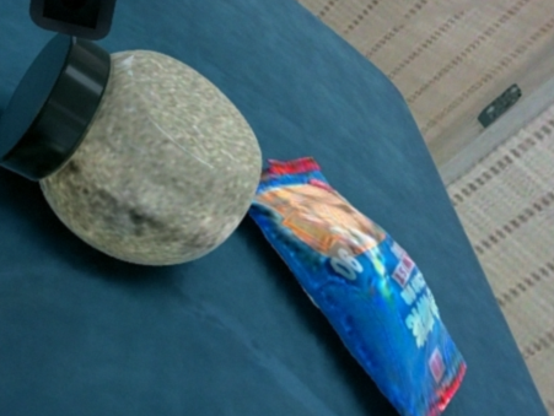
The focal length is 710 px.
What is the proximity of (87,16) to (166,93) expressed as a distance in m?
0.09

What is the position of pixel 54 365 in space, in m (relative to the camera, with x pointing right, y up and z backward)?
(-0.077, -0.054, -0.248)

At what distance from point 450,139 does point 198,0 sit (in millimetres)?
438

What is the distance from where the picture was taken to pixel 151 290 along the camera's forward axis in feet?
1.02

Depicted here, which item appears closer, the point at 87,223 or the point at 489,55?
the point at 87,223

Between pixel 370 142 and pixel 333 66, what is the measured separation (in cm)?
12.4

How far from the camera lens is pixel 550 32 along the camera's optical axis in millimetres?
853

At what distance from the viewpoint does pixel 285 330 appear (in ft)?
1.19

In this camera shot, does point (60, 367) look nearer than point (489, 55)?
Yes

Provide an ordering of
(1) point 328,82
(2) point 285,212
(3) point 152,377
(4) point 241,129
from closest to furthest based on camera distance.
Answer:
(3) point 152,377
(4) point 241,129
(2) point 285,212
(1) point 328,82

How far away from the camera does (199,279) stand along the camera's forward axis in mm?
340

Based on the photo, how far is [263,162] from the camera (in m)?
0.47

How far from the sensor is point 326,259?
1.232ft

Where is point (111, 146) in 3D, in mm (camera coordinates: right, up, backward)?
(-61, 23, -264)

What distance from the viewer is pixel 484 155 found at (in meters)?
0.87

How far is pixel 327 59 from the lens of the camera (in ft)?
2.47

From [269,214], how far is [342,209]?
0.185 feet
